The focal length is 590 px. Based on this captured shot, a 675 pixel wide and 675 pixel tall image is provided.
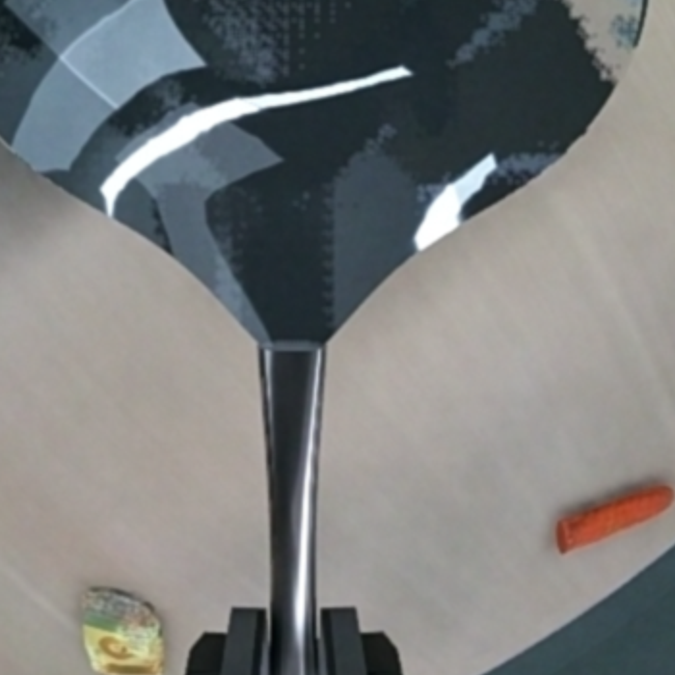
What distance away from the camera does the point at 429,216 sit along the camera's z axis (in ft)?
0.256

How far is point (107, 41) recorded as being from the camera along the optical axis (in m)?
0.058

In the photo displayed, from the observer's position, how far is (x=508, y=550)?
249 millimetres

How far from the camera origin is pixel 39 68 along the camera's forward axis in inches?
2.19

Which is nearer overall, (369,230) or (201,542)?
(369,230)

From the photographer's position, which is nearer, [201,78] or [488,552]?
[201,78]

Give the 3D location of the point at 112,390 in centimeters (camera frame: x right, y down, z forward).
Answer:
(-8.1, 2.1, 20.3)

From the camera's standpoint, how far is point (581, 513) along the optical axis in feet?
0.794

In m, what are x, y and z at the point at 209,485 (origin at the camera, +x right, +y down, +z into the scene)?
(-0.049, 0.058, 0.220)

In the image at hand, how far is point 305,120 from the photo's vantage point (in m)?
0.074

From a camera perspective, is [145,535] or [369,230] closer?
[369,230]

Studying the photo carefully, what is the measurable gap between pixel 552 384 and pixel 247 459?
4.75 inches

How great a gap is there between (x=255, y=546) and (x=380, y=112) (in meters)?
0.202

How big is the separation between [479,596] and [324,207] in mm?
238

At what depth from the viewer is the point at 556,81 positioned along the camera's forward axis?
0.193ft

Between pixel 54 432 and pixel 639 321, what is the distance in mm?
234

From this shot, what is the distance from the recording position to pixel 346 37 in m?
0.065

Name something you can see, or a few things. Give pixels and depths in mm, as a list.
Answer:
- small yellow wrapped candy (124, 647): 234 mm
